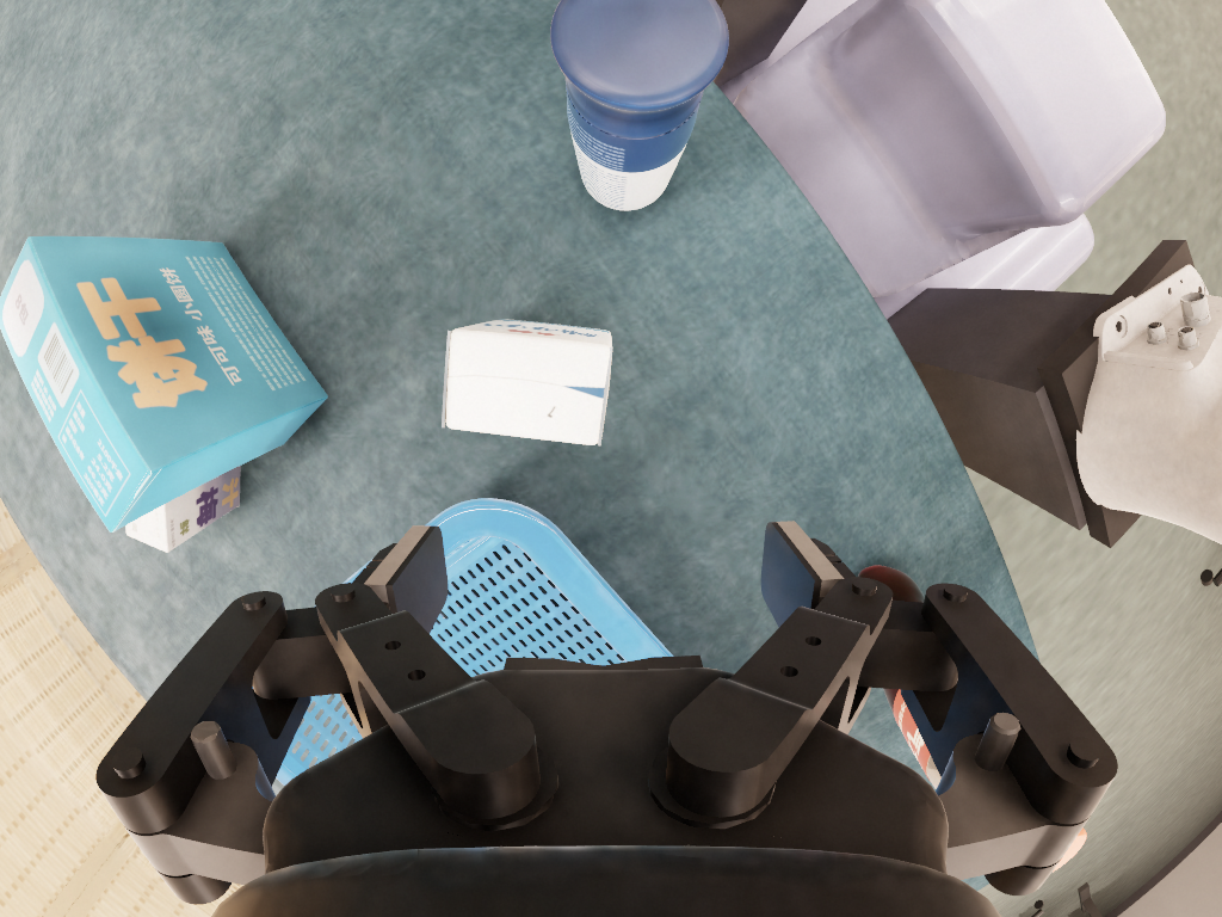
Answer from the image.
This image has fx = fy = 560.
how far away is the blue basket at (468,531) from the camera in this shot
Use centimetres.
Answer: 23.2
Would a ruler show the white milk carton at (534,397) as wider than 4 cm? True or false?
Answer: True.
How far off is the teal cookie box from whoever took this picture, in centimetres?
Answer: 18.2
